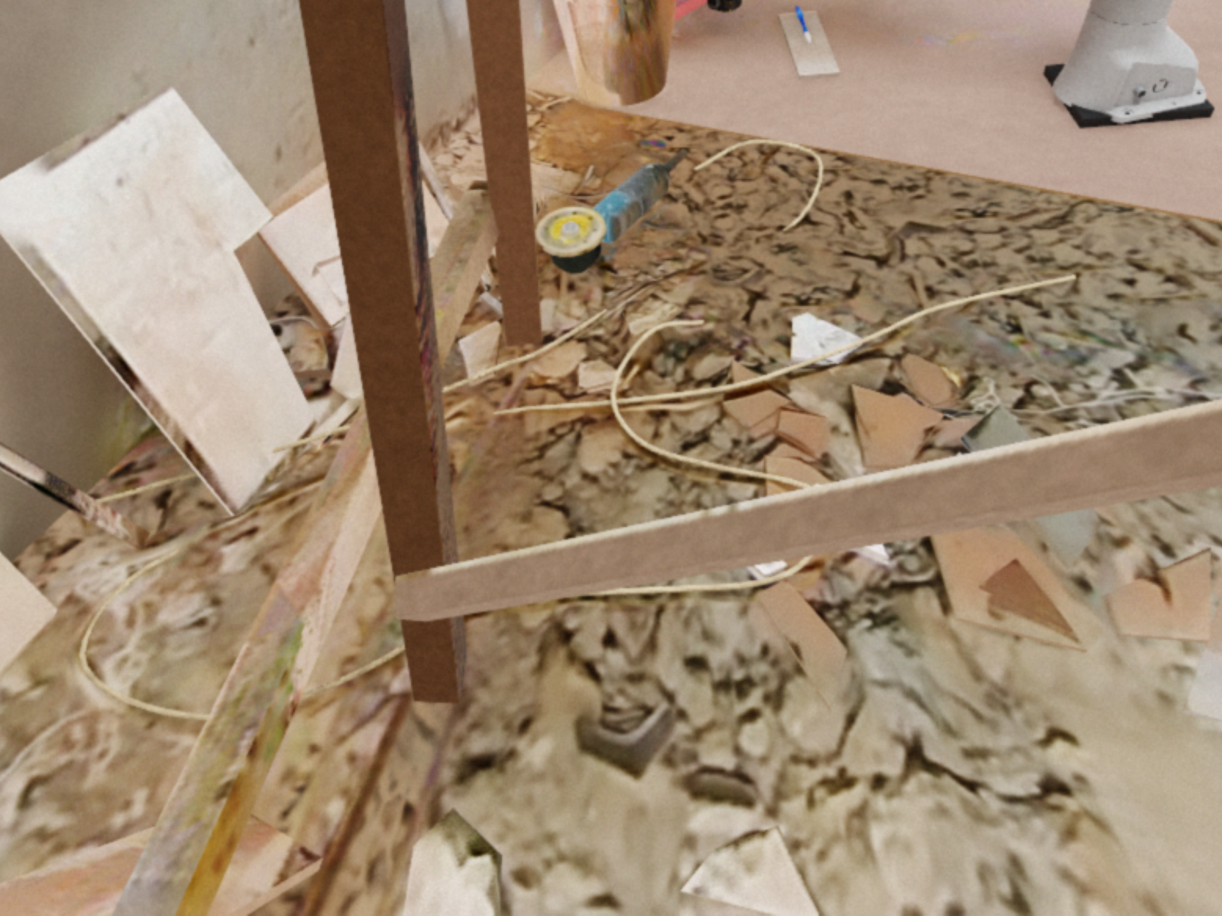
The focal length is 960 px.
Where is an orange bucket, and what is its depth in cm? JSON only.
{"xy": [631, 19], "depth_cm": 153.0}
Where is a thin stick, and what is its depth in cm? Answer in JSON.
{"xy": [7, 465], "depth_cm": 99.8}
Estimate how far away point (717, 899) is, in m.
0.816
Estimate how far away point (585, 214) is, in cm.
136.8
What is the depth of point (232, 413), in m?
1.142
